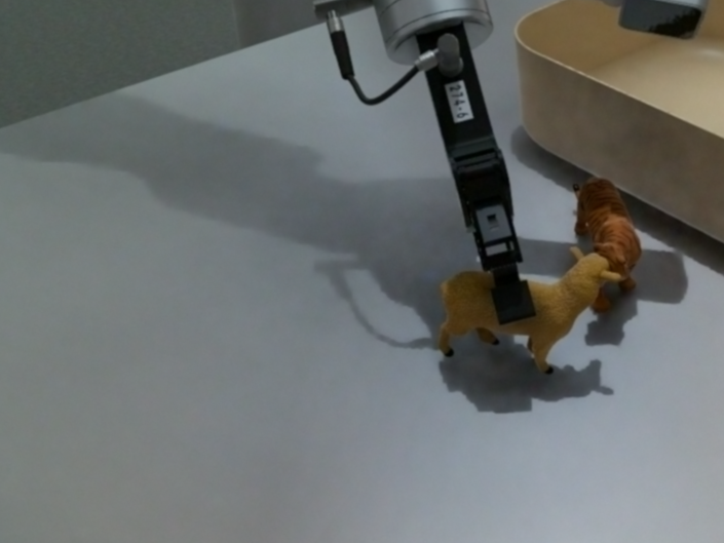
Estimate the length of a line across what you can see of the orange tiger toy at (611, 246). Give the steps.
Actual size ≈ 6.7 cm
Edges: (584, 182), (630, 290)
Apparent size = √((630 - 584)² + (290 - 182)²) = 117 px
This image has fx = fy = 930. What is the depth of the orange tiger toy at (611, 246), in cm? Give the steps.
Depth = focal length × actual size / apparent size = 930 × 6.7 / 117 = 53.3 cm
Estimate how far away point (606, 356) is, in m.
0.49
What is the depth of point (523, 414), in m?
0.46
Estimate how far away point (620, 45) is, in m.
0.74
